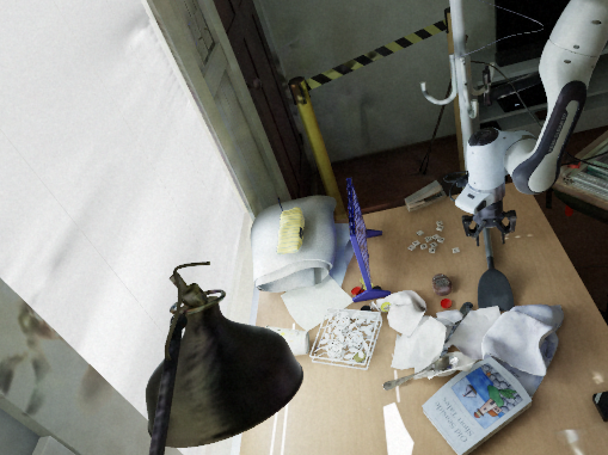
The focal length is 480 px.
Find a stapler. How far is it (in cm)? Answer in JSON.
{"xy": [434, 192], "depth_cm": 158.7}
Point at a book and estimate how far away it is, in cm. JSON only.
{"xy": [484, 406], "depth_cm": 103.4}
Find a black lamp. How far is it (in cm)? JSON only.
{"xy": [228, 362], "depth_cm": 57.3}
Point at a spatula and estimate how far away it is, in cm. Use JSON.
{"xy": [490, 288], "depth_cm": 126.3}
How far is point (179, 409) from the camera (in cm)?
54.8
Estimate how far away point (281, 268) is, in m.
1.416
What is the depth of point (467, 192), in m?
1.210
